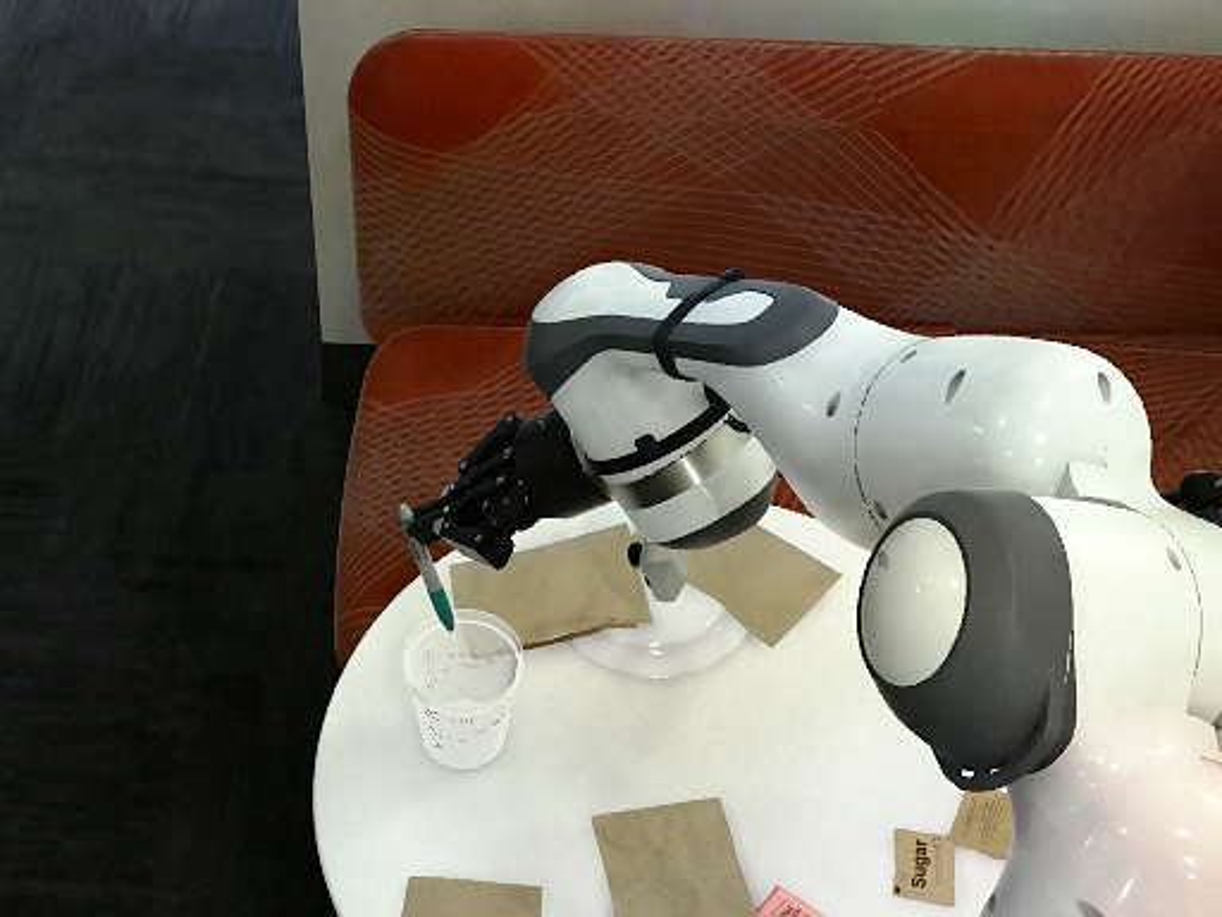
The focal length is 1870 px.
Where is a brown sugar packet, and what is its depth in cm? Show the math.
Location: (912, 856)
Edge pixels: (895, 866), (954, 869)
Size in the image = sqrt((954 - 895)^2 + (869 - 866)^2) = 59 px
Physical size ≈ 4.7 cm
Depth = focal length * physical size / size in the image = 1870 * 4.7 / 59 = 149.0 cm
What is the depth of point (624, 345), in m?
1.027
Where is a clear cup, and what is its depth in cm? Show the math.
Location: (449, 696)
Edge pixels: (463, 609), (463, 768)
Size in the image = 768 - 609 = 159 px
Physical size ≈ 13.0 cm
Depth = focal length * physical size / size in the image = 1870 * 13.0 / 159 = 152.9 cm
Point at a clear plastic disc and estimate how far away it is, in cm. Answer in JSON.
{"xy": [664, 645], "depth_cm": 159.9}
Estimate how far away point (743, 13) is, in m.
2.270
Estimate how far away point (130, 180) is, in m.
3.087
